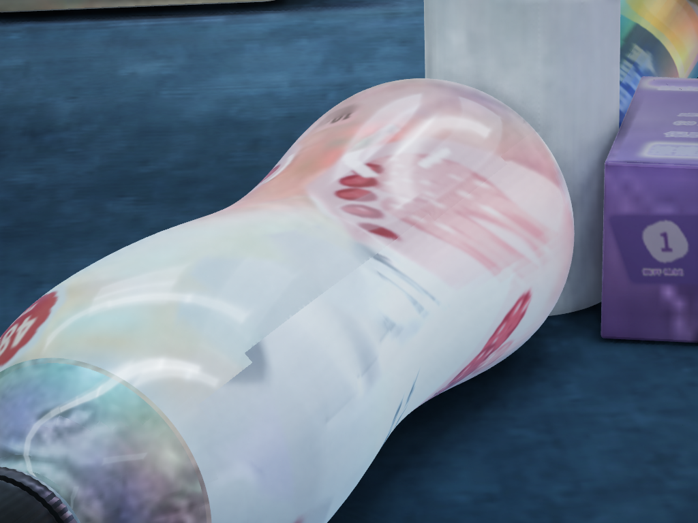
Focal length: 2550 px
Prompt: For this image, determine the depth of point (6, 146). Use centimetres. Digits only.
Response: 74.5

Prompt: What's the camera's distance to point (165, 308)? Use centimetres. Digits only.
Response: 45.5

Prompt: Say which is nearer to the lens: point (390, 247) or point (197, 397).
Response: point (197, 397)

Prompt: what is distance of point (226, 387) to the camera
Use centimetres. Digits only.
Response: 44.8

